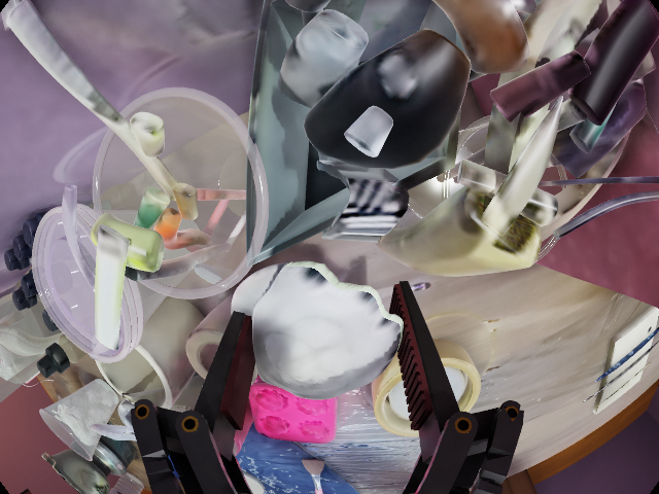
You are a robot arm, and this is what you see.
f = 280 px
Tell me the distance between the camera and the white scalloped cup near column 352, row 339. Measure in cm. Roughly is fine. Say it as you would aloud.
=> eleven centimetres
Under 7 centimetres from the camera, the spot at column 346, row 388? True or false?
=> false
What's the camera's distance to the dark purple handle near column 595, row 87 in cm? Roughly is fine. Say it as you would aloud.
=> three centimetres
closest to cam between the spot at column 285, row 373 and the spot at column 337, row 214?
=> the spot at column 337, row 214
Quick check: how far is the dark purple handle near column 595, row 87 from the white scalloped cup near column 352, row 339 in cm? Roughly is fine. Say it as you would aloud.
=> eleven centimetres
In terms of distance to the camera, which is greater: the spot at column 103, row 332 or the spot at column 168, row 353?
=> the spot at column 168, row 353
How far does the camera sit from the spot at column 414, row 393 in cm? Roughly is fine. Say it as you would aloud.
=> ten centimetres
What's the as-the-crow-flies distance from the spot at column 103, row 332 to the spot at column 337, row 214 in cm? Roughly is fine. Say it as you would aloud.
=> eight centimetres
